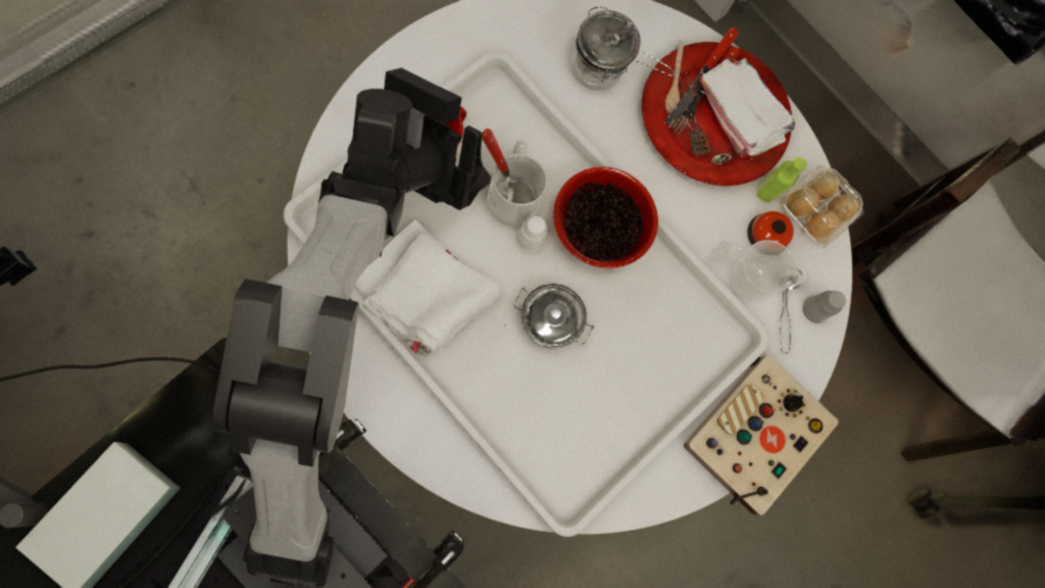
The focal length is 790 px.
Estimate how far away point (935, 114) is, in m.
2.012
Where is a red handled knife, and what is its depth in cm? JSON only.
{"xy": [710, 64], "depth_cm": 133.0}
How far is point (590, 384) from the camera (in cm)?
120.4
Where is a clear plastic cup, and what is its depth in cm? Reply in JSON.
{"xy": [755, 279], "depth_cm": 127.9}
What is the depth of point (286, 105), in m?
2.033
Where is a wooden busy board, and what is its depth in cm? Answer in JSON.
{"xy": [745, 446], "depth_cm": 118.5}
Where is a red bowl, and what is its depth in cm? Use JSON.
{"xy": [648, 215], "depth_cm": 123.2}
